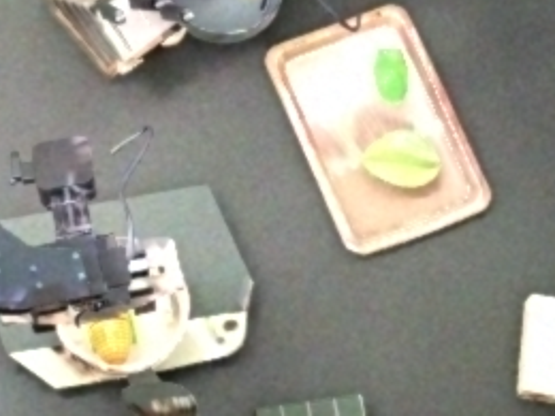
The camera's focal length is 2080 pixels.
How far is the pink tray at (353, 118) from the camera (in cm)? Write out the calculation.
Actual size ≈ 15.0 cm
Opposite edges: (307, 159), (447, 98)
Apparent size = sqrt((447 - 307)^2 + (159 - 98)^2) = 153 px
Distance = focal length * actual size / apparent size = 2080 * 15.0 / 153 = 203.9 cm
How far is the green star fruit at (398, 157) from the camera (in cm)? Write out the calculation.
Actual size ≈ 6.0 cm
Opposite edges: (379, 138), (424, 184)
Apparent size = sqrt((424 - 379)^2 + (184 - 138)^2) = 64 px
Distance = focal length * actual size / apparent size = 2080 * 6.0 / 64 = 195.0 cm
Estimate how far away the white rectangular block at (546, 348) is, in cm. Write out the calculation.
Actual size ≈ 9.3 cm
Opposite edges: (542, 400), (550, 299)
Apparent size = sqrt((550 - 542)^2 + (400 - 299)^2) = 101 px
Distance = focal length * actual size / apparent size = 2080 * 9.3 / 101 = 191.5 cm
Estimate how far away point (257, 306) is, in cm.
194.9
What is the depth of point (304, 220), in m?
1.977
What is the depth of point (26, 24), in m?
2.054
